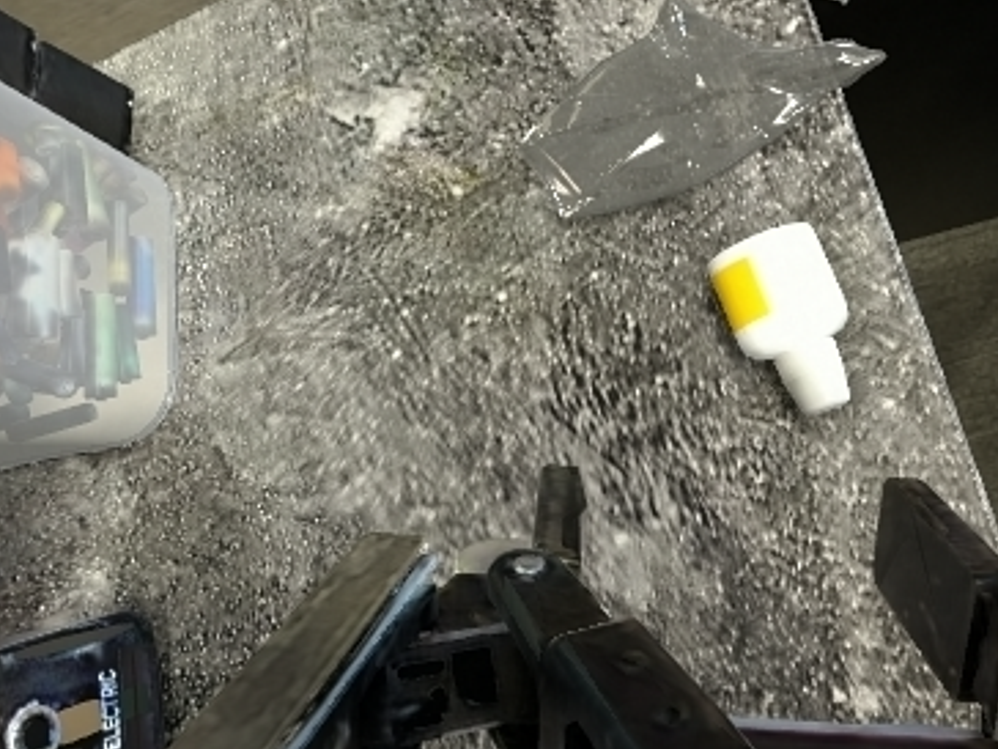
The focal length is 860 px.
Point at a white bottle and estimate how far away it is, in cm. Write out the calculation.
Position in the image: (774, 314)
Edge pixels: (756, 235), (800, 345)
Size in pixels = √((800 − 756)² + (345 − 235)²) = 118 px
Actual size ≈ 4.4 cm
Distance from the camera = focal length × actual size / size in pixels = 860 × 4.4 / 118 = 32.1 cm
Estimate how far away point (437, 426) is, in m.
0.381
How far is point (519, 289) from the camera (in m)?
0.378
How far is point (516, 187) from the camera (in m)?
0.386
